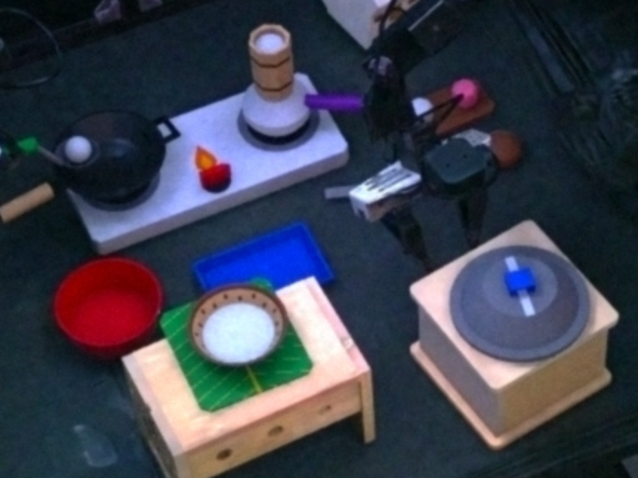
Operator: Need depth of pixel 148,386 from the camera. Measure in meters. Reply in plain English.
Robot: Depth: 2.05 m.
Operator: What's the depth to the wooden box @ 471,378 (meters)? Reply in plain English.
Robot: Estimated at 2.11 m.
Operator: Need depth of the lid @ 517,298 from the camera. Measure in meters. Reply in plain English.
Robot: About 2.07 m.
